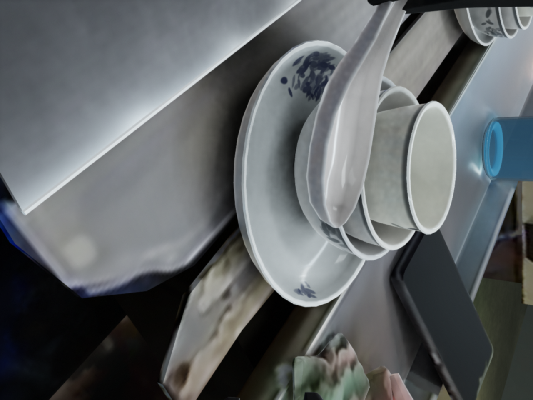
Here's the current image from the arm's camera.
aligned with the spot at (393,118) within 3 centimeters?
no
aligned with the spoon within 1.7 centimeters?
no
aligned with the spot at (188,68) within 4 centimeters?
no
The black phone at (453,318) sideways from the fingers: how far? Tell me briefly.
It's 14.4 centimeters to the right.
Is the spot at (36,342) located on the left relative to the gripper in this image?
yes
What is the depth value of the black phone? Tell me briefly.
About 41.8 centimeters.
